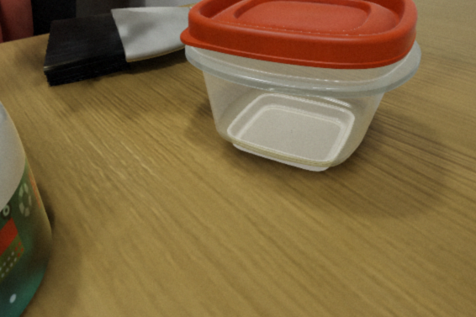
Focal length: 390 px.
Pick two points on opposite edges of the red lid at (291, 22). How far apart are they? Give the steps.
True size ≈ 10.4 cm
Edges: (188, 14), (416, 33)
Size in pixels = √((416 − 188)² + (33 − 14)²) = 229 px
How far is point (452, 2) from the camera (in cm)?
54.4
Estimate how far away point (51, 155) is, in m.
0.235
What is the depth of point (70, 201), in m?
0.201
